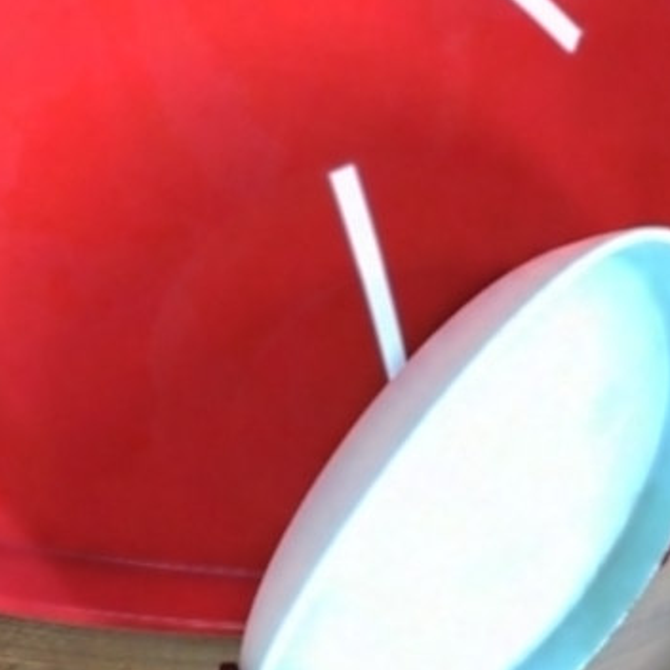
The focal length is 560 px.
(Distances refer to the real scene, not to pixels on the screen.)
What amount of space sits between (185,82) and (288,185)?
0.031 meters

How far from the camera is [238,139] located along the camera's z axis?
11.1cm

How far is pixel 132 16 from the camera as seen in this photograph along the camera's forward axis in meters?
0.092

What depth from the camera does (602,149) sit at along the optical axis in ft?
0.509

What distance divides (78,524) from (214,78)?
115 mm

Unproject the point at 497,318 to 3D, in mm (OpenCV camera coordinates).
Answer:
(26, -3, 86)

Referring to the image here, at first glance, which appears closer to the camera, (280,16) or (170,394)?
(280,16)

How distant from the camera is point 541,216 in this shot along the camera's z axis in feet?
0.505

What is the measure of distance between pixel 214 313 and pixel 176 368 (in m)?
0.016

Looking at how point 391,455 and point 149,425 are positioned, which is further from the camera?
point 149,425

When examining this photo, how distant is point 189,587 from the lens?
149mm

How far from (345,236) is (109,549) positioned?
104mm

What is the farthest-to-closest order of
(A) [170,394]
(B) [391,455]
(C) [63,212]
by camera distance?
(A) [170,394], (C) [63,212], (B) [391,455]

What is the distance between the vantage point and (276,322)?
5.19 inches

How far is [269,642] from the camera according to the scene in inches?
3.16

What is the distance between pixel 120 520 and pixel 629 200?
0.602 feet

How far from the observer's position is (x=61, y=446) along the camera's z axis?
0.396 ft

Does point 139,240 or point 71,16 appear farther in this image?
point 139,240

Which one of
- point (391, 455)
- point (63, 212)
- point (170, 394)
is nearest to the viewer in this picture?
point (391, 455)

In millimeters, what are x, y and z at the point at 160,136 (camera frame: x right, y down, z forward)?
(-33, -40, 104)

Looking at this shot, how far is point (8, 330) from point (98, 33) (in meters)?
0.065

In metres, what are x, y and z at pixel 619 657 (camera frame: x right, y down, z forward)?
(0.276, 0.276, 0.415)

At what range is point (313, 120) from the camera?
0.381 ft
